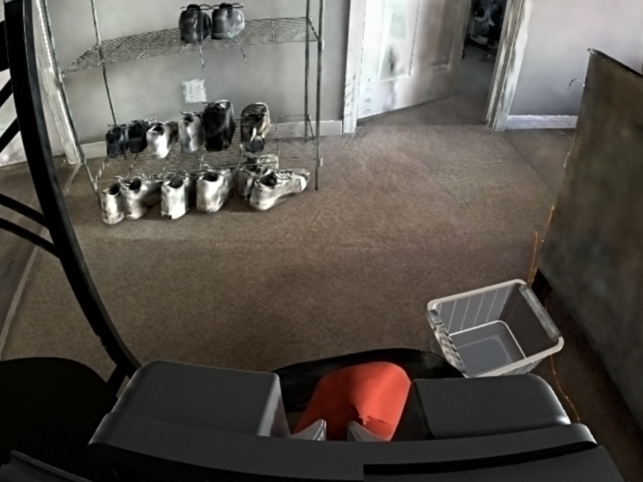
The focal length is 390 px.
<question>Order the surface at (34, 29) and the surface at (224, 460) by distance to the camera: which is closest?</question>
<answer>The surface at (224, 460)</answer>
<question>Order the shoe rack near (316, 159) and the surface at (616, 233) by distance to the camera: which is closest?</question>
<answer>The surface at (616, 233)</answer>
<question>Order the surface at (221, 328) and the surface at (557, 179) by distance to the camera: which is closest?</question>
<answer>The surface at (221, 328)</answer>
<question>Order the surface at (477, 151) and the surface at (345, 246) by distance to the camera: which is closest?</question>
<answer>The surface at (345, 246)</answer>
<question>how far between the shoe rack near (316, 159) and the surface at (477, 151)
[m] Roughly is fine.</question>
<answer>0.9 meters</answer>
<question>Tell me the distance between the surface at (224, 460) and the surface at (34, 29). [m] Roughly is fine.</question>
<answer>2.0 meters</answer>
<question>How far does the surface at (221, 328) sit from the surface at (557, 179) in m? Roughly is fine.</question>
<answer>1.6 meters</answer>
